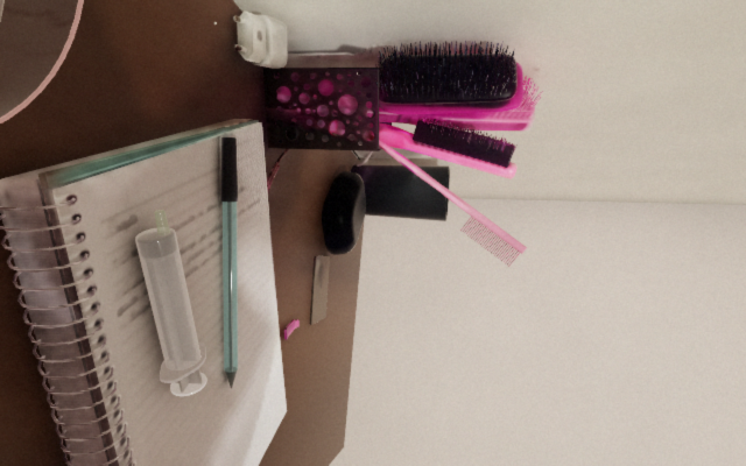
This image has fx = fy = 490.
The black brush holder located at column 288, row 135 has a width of 6.8 centimeters.
